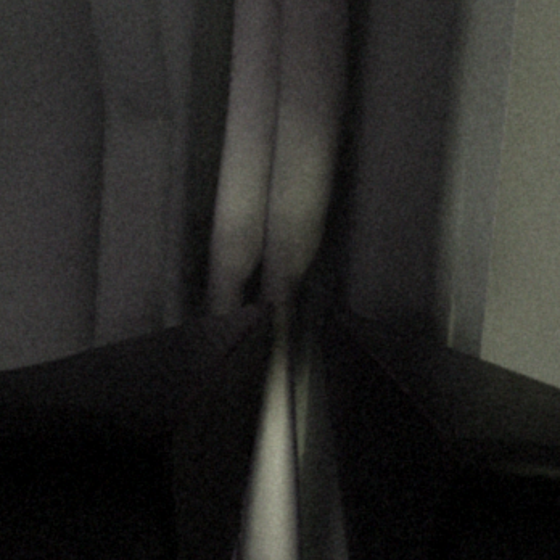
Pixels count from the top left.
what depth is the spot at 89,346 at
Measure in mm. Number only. 128
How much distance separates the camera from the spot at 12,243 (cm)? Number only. 12.4
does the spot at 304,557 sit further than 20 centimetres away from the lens no
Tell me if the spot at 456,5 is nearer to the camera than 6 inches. yes
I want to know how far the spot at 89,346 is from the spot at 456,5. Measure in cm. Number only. 11.8
